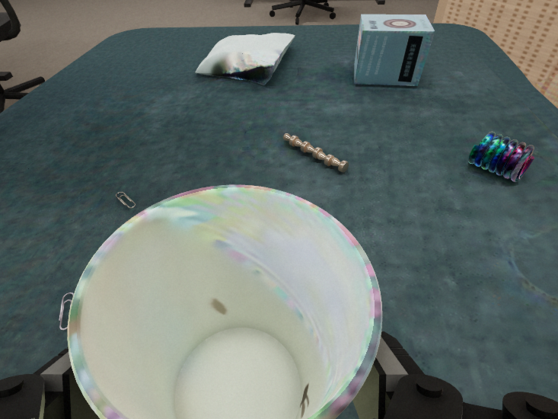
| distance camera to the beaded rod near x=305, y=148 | 13.7 inches |
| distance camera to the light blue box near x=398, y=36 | 16.4 inches |
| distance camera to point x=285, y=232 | 4.7 inches |
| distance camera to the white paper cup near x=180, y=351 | 5.6 inches |
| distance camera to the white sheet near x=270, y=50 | 18.9 inches |
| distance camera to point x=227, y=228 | 4.8 inches |
